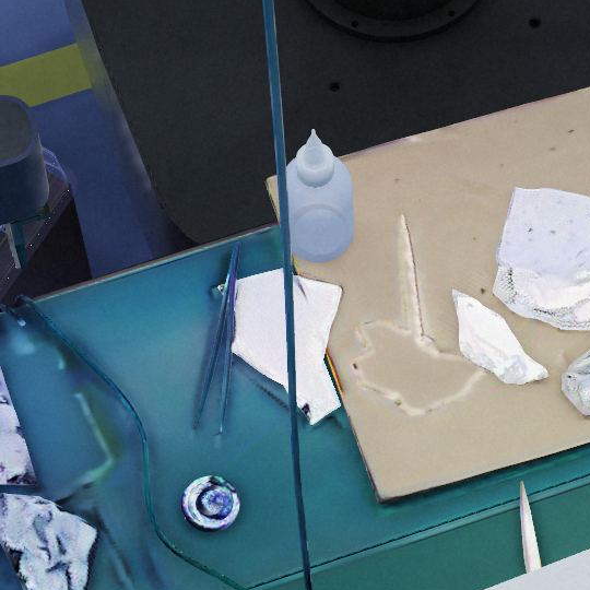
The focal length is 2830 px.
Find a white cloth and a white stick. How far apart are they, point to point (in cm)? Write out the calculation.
White cloth: at (491, 340), depth ~ 198.3 cm
White stick: at (534, 564), depth ~ 192.3 cm
Gap across the image ~ 15.5 cm
Depth gap = 198.3 - 192.3 = 6.0 cm
Total distance = sqrt(gap across the image**2 + depth gap**2) = sqrt(15.5**2 + 6.0**2) = 16.6 cm
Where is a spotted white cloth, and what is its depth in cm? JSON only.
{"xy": [553, 224], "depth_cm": 202.3}
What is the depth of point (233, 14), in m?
2.618
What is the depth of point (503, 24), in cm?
261.4
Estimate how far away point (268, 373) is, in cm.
197.7
